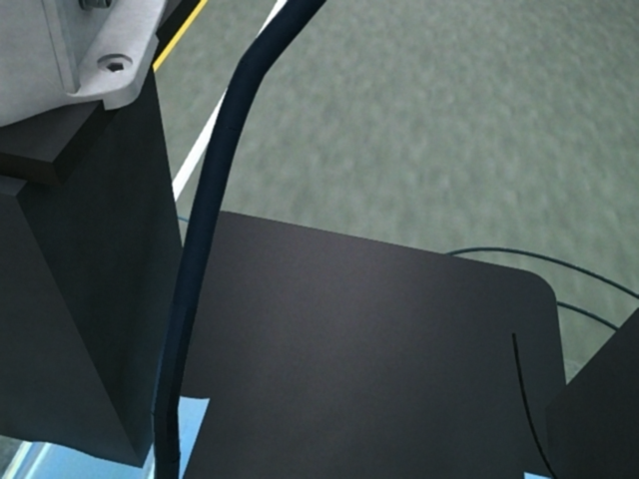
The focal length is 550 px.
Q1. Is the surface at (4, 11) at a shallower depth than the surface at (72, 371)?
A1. Yes

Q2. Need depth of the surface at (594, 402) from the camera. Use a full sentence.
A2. Seen from the camera, the surface at (594, 402) lies at a depth of 45.1 centimetres.

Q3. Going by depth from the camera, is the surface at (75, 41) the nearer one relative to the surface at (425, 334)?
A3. Yes

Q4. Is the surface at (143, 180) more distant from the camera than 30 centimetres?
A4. Yes

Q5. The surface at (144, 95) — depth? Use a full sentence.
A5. The depth of the surface at (144, 95) is 33.4 centimetres.

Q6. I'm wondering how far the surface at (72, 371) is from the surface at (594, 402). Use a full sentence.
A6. The distance of the surface at (594, 402) from the surface at (72, 371) is about 39.9 centimetres.

